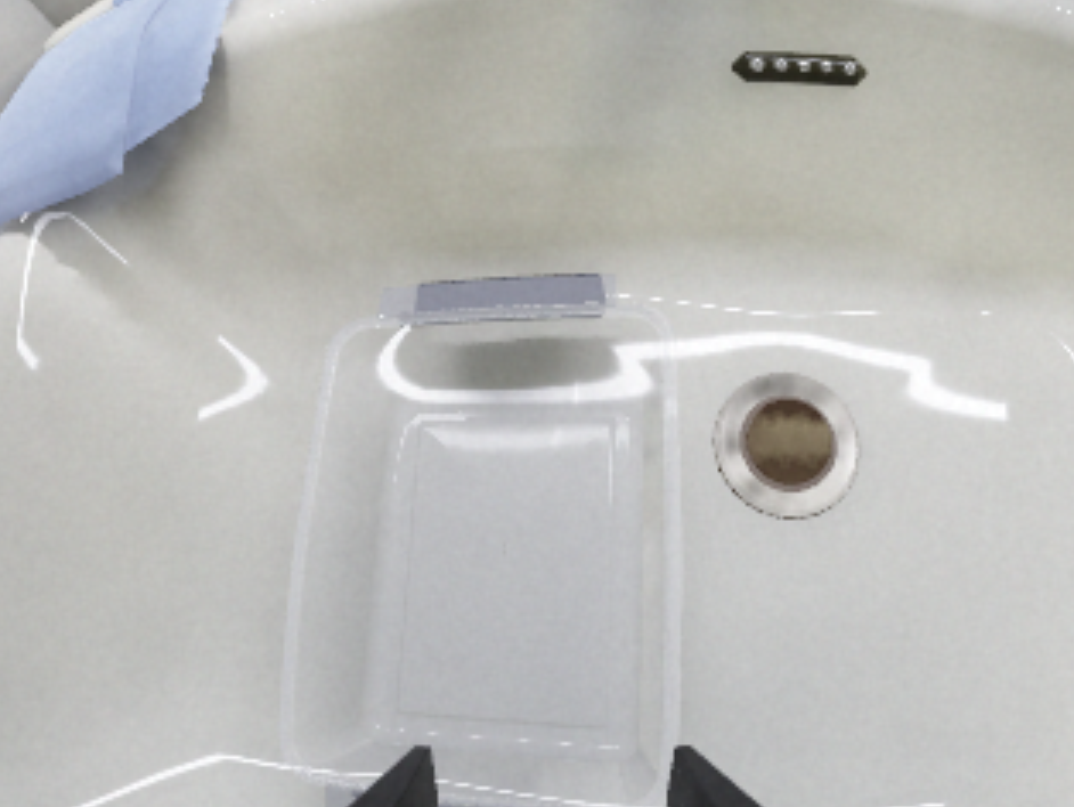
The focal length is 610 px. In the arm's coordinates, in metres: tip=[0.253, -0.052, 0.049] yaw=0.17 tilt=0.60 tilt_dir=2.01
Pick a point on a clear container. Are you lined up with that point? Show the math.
Clear container: at (579, 644)
Where the gripper would land, going straight down: (602, 710)
Error right in the image ≈ -0.008 m
Error up in the image ≈ 0.024 m
Image right, in the arm's axes = (cos(yaw), sin(yaw)) = (cos(0.17), sin(0.17)) = (0.986, 0.169)
Image up, in the arm's axes = (-sin(yaw), cos(yaw)) = (-0.169, 0.986)
Move = error right · image right + error up · image up = -0.008 · (0.986, 0.169) + 0.024 · (-0.169, 0.986) = (-0.012, 0.022) m
Target = tip + move = (0.253, -0.052) + (-0.012, 0.022) = (0.241, -0.030) m
Distance to move = √((-0.012)² + 0.022²) = 0.025 m
Lined up (within 0.02 m)? 0.025 ≥ 0.02, so no
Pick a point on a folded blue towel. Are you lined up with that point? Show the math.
Folded blue towel: at (49, 114)
Where the gripper would land, going straight down: (602, 710)
Error right in the image ≈ -0.205 m
Error up in the image ≈ 0.215 m
Image right, in the arm's axes = (cos(yaw), sin(yaw)) = (cos(0.17), sin(0.17)) = (0.986, 0.169)
Image up, in the arm's axes = (-sin(yaw), cos(yaw)) = (-0.169, 0.986)
Move = error right · image right + error up · image up = -0.205 · (0.986, 0.169) + 0.215 · (-0.169, 0.986) = (-0.238, 0.177) m
Target = tip + move = (0.253, -0.052) + (-0.238, 0.177) = (0.015, 0.125) m
Distance to move = √((-0.238)² + 0.177²) = 0.297 m
Lined up (within 0.02 m)? 0.297 ≥ 0.02, so no
